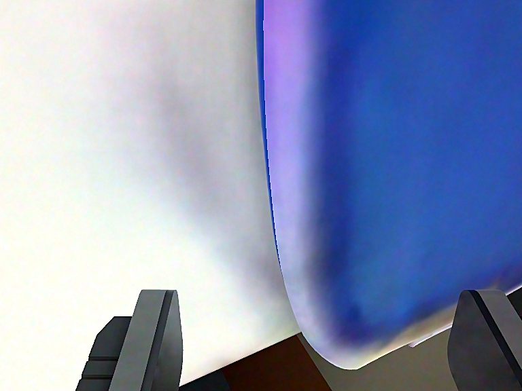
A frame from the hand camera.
Prompt: how far the point at (x=491, y=147) from gripper fingers
Response: roughly 6.5 cm

Prompt: sideways move needed to align with the point at (x=347, y=108)?
Response: right by 0.5 cm

Prompt: For alignment with the point at (x=347, y=108), how much vertical motion in the tool frame does the gripper need?
Response: up by 4.3 cm

Prompt: need the TCP aimed at the point at (x=330, y=170), camera frame up or down?
Response: up

Prompt: how far in front of the tool tip is the point at (x=330, y=170), along the approach
Response: roughly 1.6 cm

Prompt: How far forward, along the gripper's axis, is the point at (x=347, y=108) from the tips of the jaws?
Response: roughly 1.5 cm

